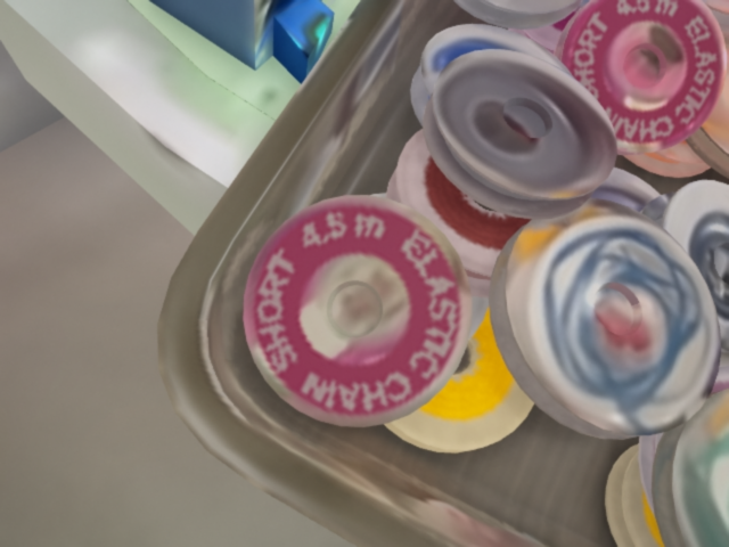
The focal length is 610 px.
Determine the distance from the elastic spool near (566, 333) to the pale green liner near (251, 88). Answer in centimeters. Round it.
13 cm

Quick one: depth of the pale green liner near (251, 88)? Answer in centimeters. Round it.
21 cm

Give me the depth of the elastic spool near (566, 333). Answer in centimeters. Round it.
15 cm

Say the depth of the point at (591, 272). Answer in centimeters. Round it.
16 cm

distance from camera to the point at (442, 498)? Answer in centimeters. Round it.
16 cm

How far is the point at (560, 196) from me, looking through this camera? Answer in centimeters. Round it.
15 cm

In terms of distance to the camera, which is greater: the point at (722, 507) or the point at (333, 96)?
the point at (333, 96)

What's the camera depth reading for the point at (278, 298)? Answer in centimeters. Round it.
15 cm

